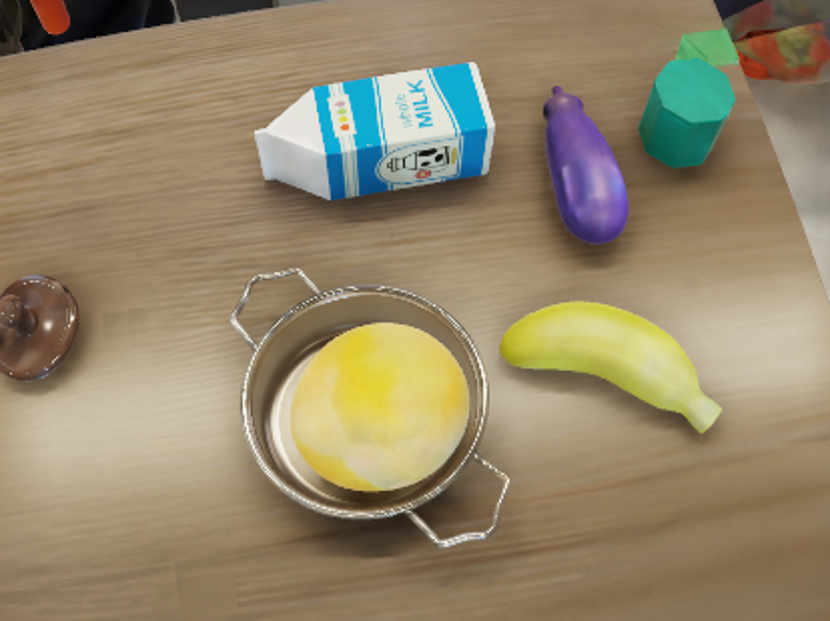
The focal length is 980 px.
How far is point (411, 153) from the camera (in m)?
0.430
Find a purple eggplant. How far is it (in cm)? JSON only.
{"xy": [594, 203], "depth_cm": 42.1}
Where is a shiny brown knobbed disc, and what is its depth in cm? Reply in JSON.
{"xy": [45, 339], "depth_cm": 40.9}
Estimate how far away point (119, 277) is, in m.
0.438
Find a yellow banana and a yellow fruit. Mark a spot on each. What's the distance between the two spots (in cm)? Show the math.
Yellow banana: pixel (656, 381), depth ≈ 39.7 cm
Yellow fruit: pixel (361, 397), depth ≈ 35.0 cm
Offset across the image ≈ 11.9 cm
Depth offset = 39.7 - 35.0 = 4.7 cm
Distance = √(offset across the image² + depth offset²) = √(11.9² + 4.7²) = 12.8 cm
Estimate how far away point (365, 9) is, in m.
0.502
